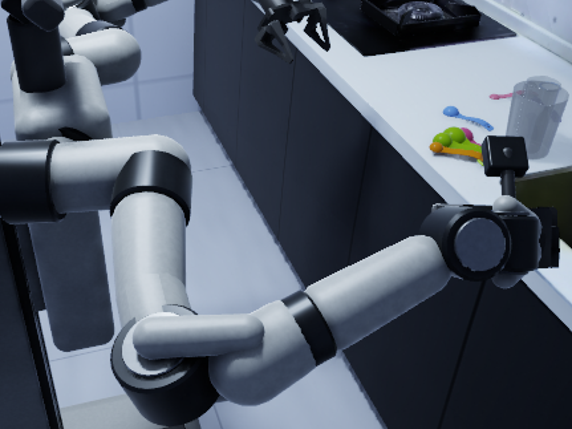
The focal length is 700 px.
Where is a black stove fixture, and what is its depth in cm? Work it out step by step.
Pixel: (372, 0)
Edge pixels: (369, 16), (465, 4)
Span in pixels = √((465 - 369)² + (16 - 4)²) = 97 px
Real span ≈ 24.2 cm
Distance from the camera = focal length · real span / span in pixels = 700 · 24.2 / 97 = 174.6 cm
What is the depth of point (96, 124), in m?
0.847
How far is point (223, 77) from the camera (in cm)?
254.6
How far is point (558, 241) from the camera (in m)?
0.774
